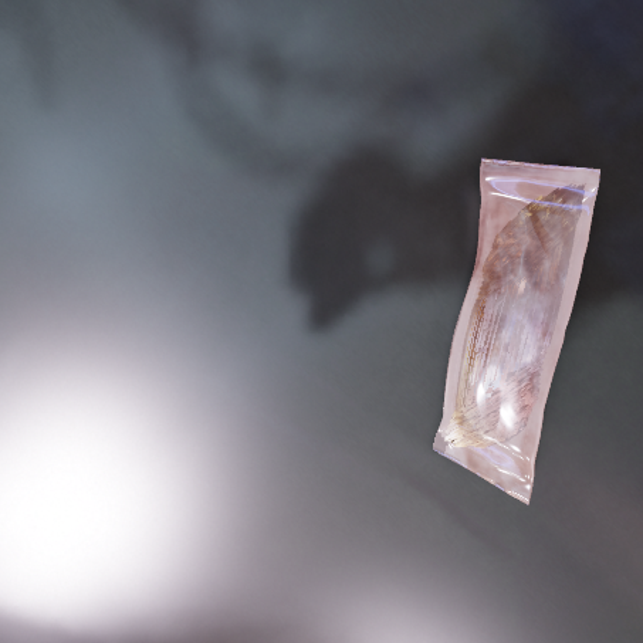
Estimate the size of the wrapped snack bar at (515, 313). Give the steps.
Actual span ~ 12.5 cm
Endpoints: (487, 480), (541, 164)
Span in the image = sqrt((541 - 487)**2 + (480 - 164)**2) = 321 px
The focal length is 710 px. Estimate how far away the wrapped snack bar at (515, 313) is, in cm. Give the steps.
Distance from the camera = focal length * actual span / span in the image = 710 * 12.5 / 321 = 27.6 cm
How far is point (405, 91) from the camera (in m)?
0.276
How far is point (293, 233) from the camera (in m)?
0.288
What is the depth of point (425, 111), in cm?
27.7
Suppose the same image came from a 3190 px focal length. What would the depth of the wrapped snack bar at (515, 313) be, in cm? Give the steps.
Distance from the camera = focal length * actual span / span in the image = 3190 * 12.5 / 321 = 124.2 cm
